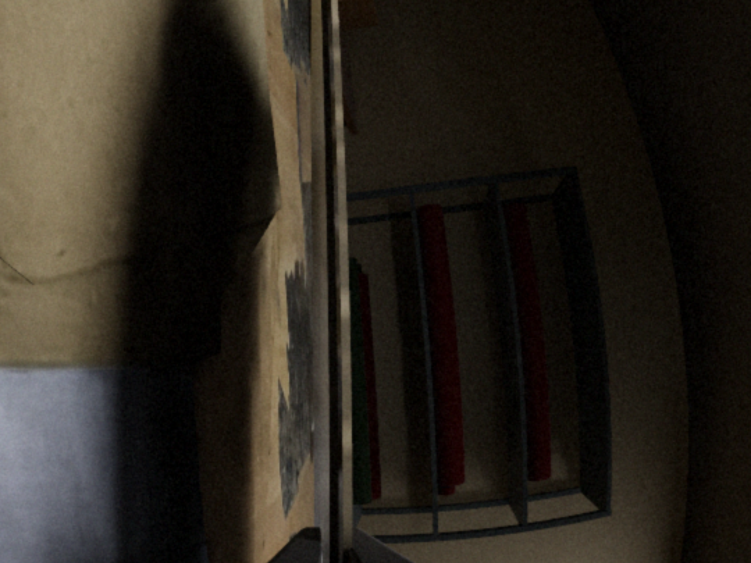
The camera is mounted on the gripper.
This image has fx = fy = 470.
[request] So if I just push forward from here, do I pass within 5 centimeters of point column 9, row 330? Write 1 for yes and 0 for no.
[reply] 0
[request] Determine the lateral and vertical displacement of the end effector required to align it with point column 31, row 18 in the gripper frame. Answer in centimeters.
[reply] Left 8.7 centimeters / up 12.3 centimeters.
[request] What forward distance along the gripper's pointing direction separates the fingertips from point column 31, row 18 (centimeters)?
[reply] Around 3.4 centimeters.
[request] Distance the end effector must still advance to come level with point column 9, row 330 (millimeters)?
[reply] Around 33 millimeters.
